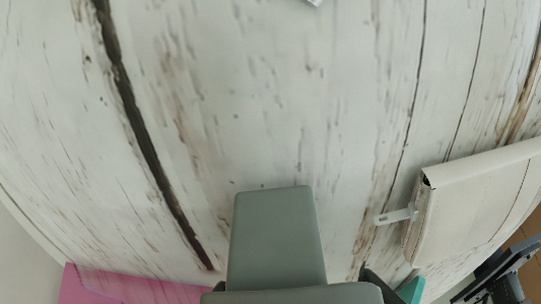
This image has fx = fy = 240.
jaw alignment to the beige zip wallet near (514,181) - 5.2 in right, 1.5 in up
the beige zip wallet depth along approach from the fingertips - 0.8 in
